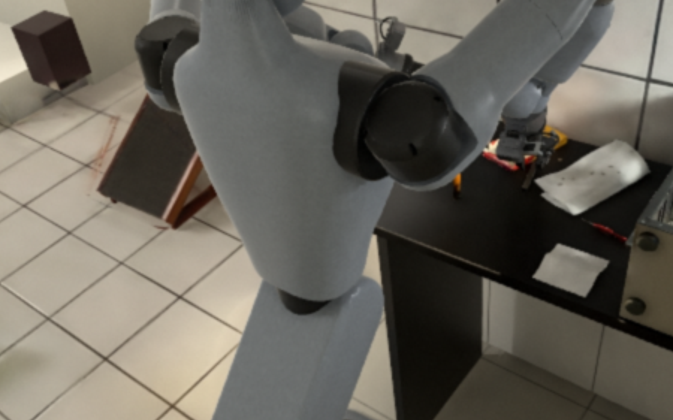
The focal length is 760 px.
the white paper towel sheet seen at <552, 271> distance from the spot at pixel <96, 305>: 1.67 m
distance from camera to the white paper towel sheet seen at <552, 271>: 1.26 m
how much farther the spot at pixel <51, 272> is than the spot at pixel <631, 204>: 1.24 m
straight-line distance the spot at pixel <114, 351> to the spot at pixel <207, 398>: 0.38 m
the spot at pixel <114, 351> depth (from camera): 2.30 m
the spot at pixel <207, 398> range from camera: 2.12 m
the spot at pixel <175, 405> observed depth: 2.11 m
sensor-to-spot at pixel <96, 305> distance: 2.47 m
